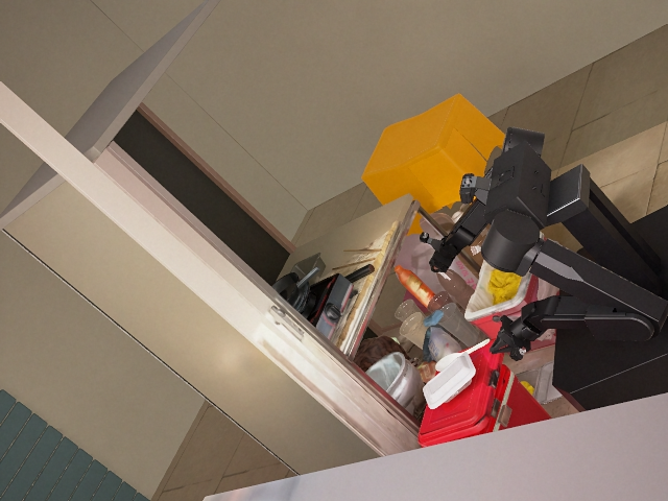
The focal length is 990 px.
Of the orange bottle at (416, 289) and point (652, 352), the one with the larger depth is the orange bottle at (416, 289).
The vector from the orange bottle at (416, 289) to point (501, 238) has a length of 3.9 feet.
From where the picture was taken, point (604, 343) is about 8.7 feet away.
